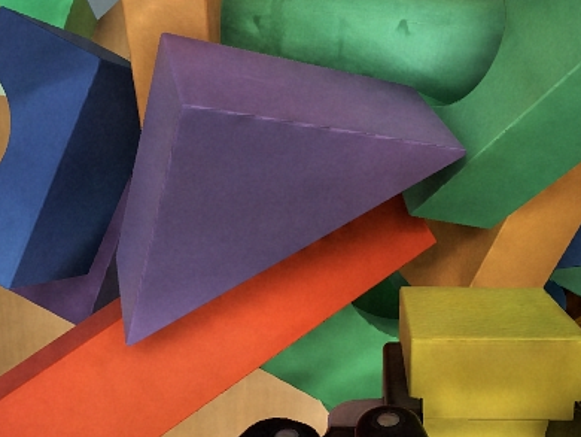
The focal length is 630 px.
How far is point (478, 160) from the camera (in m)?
0.17
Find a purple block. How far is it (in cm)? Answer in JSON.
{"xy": [231, 130], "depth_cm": 13.8}
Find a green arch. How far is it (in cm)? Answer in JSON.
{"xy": [528, 126], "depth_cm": 16.1}
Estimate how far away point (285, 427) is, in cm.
11.2
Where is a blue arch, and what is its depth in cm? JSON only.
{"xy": [60, 118], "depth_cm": 17.9}
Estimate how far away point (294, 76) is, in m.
0.16
